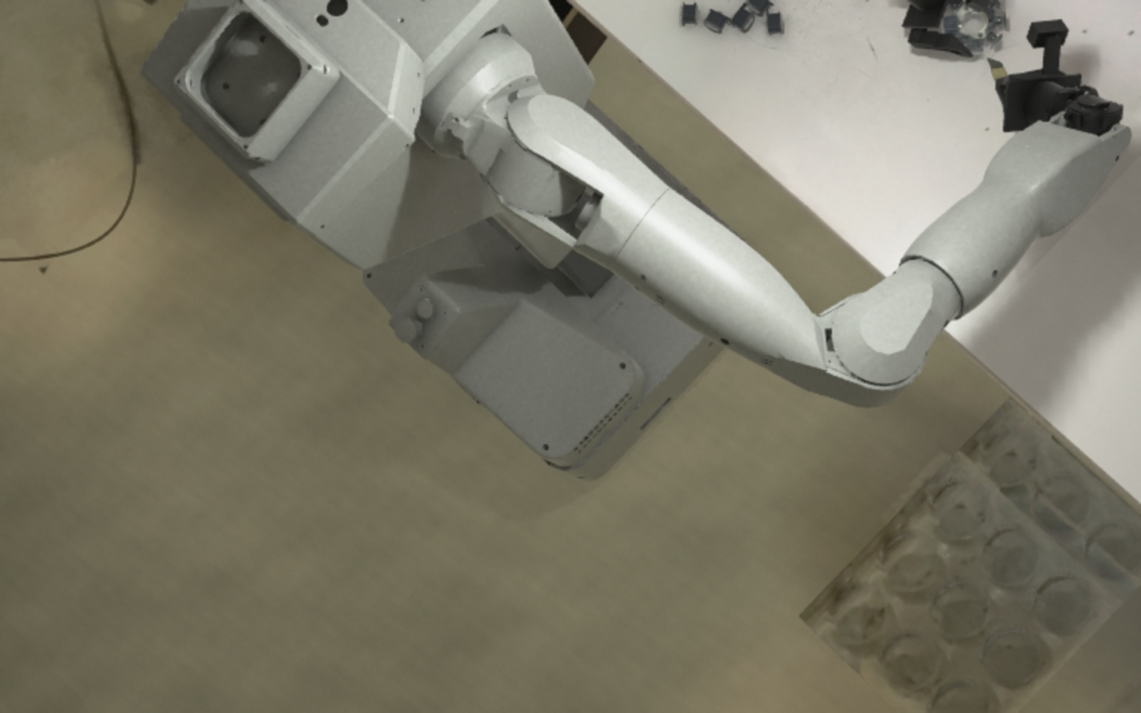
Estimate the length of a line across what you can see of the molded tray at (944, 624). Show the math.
Actual size ≈ 50.7 cm
Edge pixels: (879, 693), (1093, 472)
Apparent size = √((1093 − 879)² + (693 − 472)²) = 308 px
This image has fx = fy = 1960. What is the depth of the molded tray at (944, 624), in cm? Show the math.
Distance from the camera = focal length × actual size ÷ apparent size = 1960 × 50.7 ÷ 308 = 322.6 cm
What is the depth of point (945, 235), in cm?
221.5
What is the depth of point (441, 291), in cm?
293.8
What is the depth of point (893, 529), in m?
3.284
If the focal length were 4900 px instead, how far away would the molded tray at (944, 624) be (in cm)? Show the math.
Distance from the camera = focal length × actual size ÷ apparent size = 4900 × 50.7 ÷ 308 = 806.6 cm
